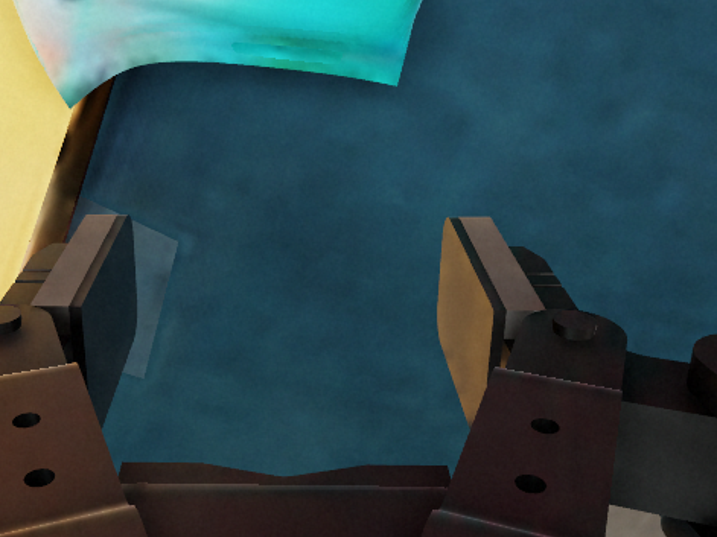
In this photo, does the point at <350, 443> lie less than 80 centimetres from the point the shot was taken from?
Yes
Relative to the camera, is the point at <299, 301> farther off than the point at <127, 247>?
Yes
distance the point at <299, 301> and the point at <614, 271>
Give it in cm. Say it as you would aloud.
Ten centimetres
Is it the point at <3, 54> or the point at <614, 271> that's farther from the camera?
The point at <614, 271>
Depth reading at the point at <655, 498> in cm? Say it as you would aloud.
Eleven centimetres
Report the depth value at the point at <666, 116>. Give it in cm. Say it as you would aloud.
Twenty-nine centimetres
